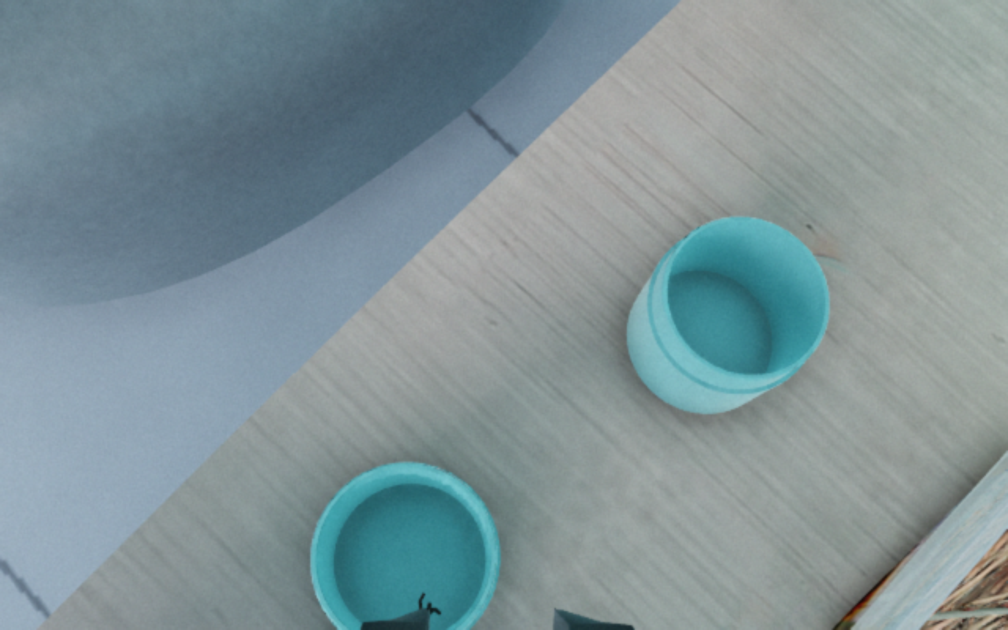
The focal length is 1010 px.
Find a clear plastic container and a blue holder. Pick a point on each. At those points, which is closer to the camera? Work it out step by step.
Clear plastic container: at (906, 600), depth: about 28.1 cm
Blue holder: at (733, 318), depth: about 34.0 cm
Compare the depths: 28.1 < 34.0
Closer: clear plastic container
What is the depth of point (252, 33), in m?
0.408
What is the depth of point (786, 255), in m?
0.305
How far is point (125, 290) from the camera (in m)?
0.544
